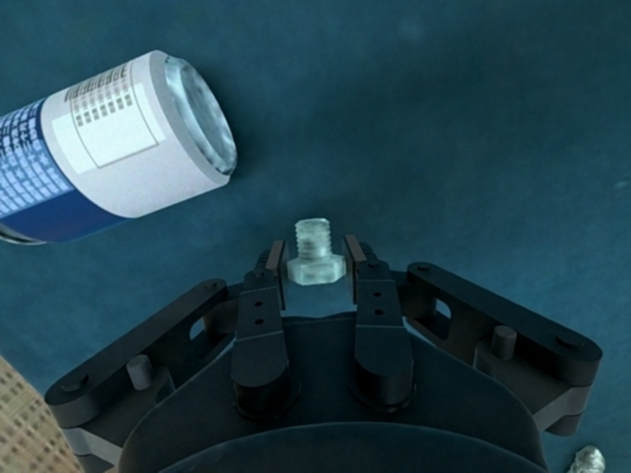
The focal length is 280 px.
1. How far back from the lens is the bolt at x=316, y=265?
13.7 centimeters
2. Which one is farther, camera-wise: the point at x=163, y=337 or the point at x=499, y=89?
The point at x=499, y=89
3. Given 20 centimeters, is the point at x=604, y=403 nearer the camera than that?
Nope
4. Which one is less deep in the scene, the point at x=39, y=140 or the point at x=68, y=429?
The point at x=68, y=429
5. From where this photo was taken, how far away is the point at x=86, y=136?
11.1 centimeters
6. How far apart, point to point, are the point at x=163, y=337 and the bolt at x=316, y=265?
7.1 centimeters
7. So how far away from us is the point at x=234, y=282 in this picture?
20.9 centimeters
